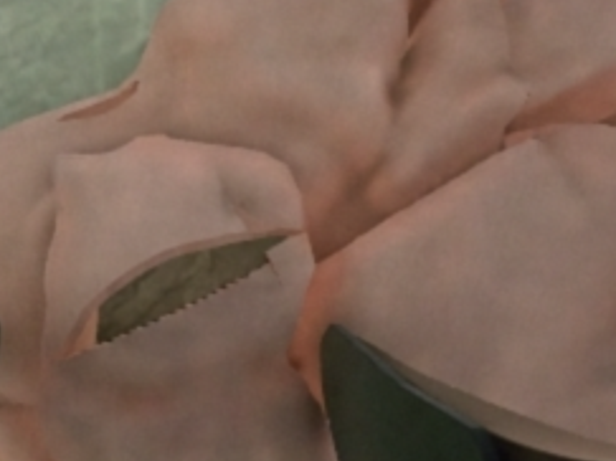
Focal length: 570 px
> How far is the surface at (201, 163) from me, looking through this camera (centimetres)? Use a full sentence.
The picture puts the surface at (201, 163) at a depth of 13.9 cm.
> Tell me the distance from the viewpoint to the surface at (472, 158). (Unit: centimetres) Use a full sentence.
In camera coordinates, the surface at (472, 158) has a depth of 18.9 cm.
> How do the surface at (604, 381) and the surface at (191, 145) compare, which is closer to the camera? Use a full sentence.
Of the surface at (604, 381) and the surface at (191, 145), the shallower in depth is the surface at (191, 145).
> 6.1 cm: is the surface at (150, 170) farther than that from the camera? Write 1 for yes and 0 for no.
1
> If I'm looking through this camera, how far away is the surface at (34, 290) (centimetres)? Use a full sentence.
Seen from the camera, the surface at (34, 290) lies at a depth of 15.4 cm.
